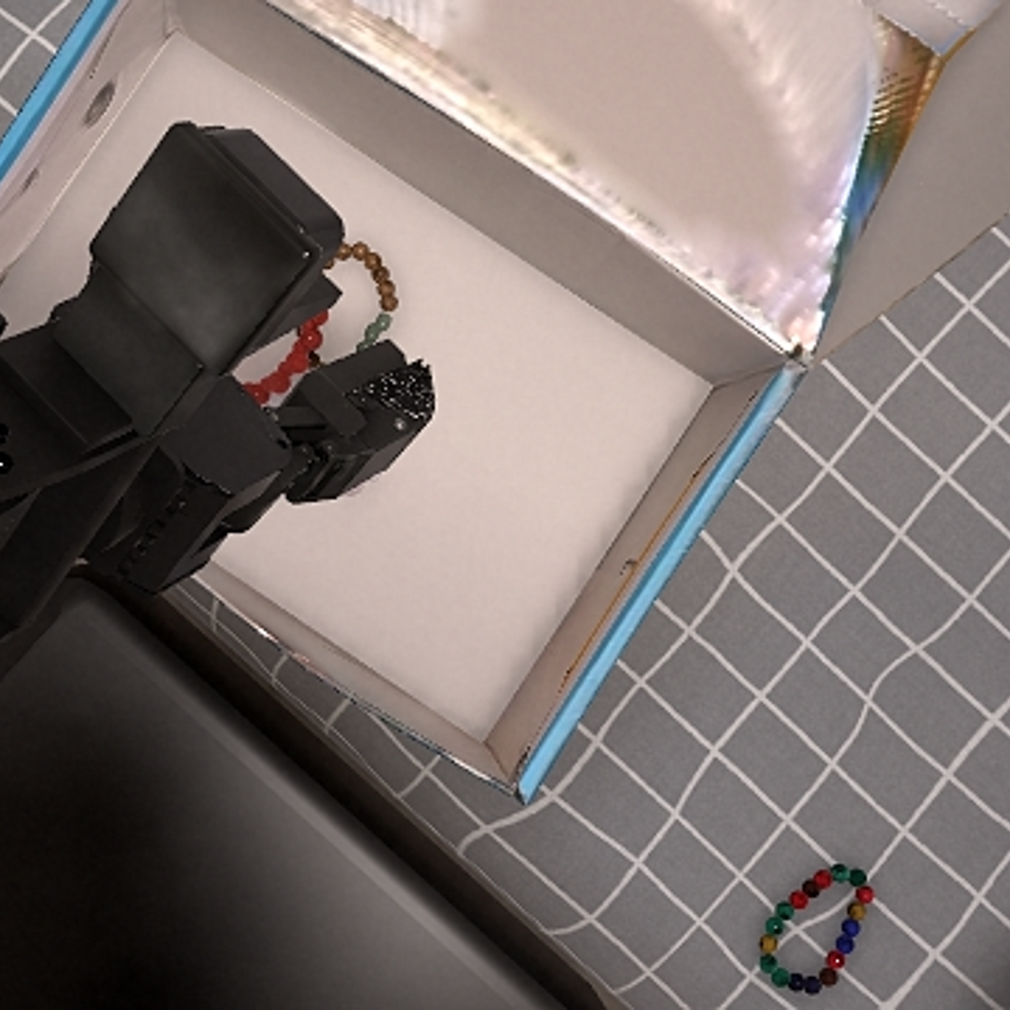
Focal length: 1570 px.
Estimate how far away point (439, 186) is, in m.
0.790
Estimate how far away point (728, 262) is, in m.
0.723
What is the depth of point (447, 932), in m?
1.121
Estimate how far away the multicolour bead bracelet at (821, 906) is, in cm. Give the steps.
Physical size ≈ 6.9 cm
Opposite edges: (788, 986), (840, 864)
Size in the image = √((840 − 788)² + (986 − 864)²) = 133 px
Depth = focal length × physical size ÷ size in the image = 1570 × 6.9 ÷ 133 = 81.5 cm
